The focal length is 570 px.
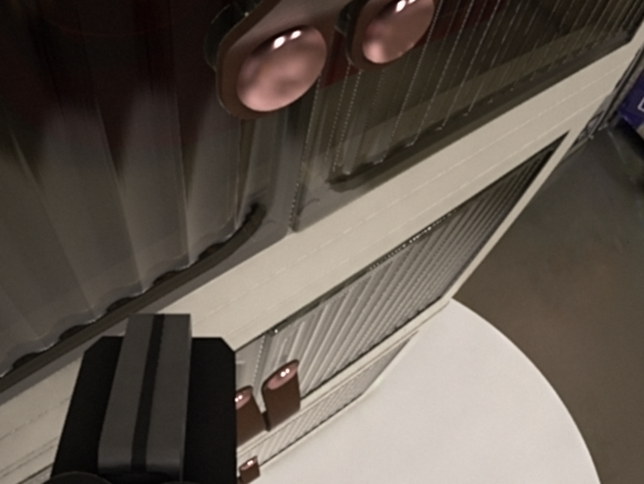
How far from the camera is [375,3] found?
0.085 metres

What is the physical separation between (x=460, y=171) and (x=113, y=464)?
163 millimetres

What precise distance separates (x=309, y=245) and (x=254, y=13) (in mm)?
98

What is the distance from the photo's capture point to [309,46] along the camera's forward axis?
8.0 centimetres

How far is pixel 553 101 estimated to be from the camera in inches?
8.37

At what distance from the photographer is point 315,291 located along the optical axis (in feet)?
0.645

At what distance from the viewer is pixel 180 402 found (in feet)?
0.245

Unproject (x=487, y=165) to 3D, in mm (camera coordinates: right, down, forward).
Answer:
(65, -30, 219)

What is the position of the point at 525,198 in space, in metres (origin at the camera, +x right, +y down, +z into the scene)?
(0.129, -0.029, 0.348)

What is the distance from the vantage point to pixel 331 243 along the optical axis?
0.168 metres

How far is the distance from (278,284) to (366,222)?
0.033 metres

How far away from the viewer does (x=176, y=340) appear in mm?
87

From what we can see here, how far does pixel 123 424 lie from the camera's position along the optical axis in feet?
0.227

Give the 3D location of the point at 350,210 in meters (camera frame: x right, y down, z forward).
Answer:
(0.008, -0.009, 0.158)

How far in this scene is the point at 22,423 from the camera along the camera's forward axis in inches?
4.82

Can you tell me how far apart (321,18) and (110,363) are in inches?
2.50
